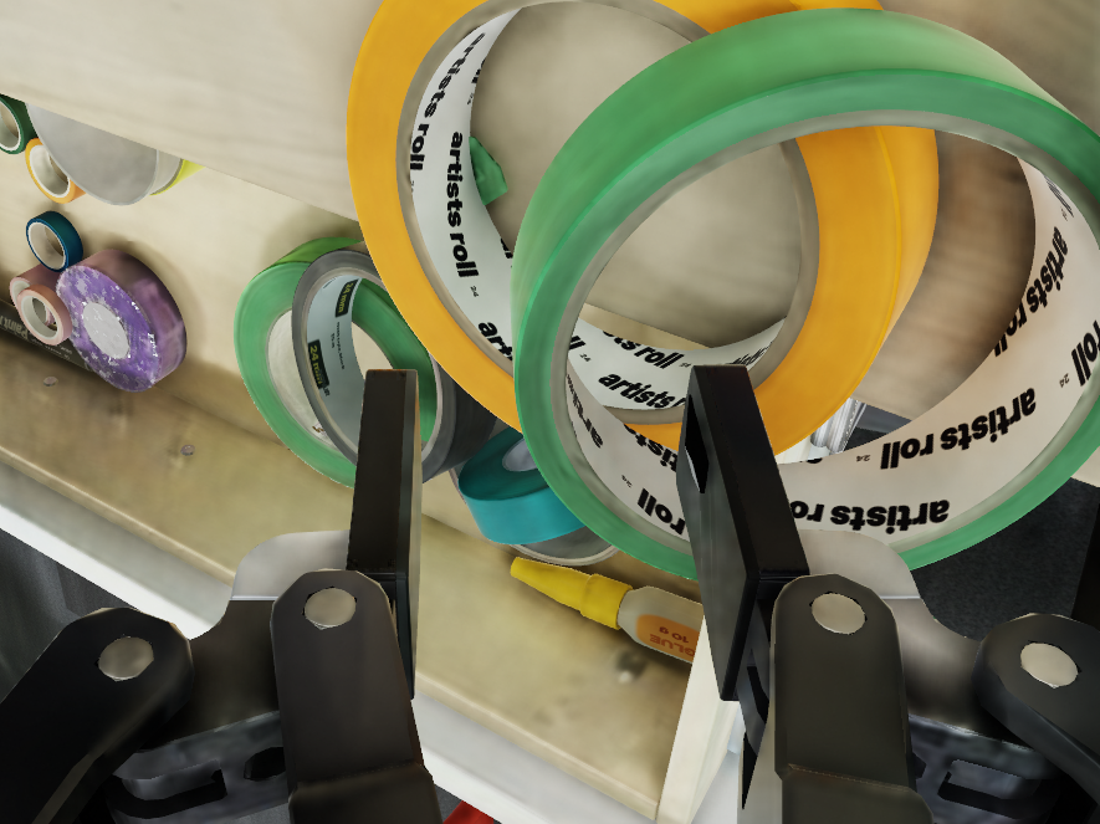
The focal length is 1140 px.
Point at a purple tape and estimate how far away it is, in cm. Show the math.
Pixel: (129, 325)
Edge pixels: (82, 261), (161, 379)
Size in pixels = √((161 − 82)² + (379 − 261)²) = 142 px
Actual size ≈ 7.1 cm
Distance from the camera = focal length × actual size ÷ size in pixels = 1140 × 7.1 ÷ 142 = 57.0 cm
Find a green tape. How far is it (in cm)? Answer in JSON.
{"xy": [835, 75], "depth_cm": 13.9}
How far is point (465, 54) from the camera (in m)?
0.210
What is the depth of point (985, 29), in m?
0.174
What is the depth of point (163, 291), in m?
0.576
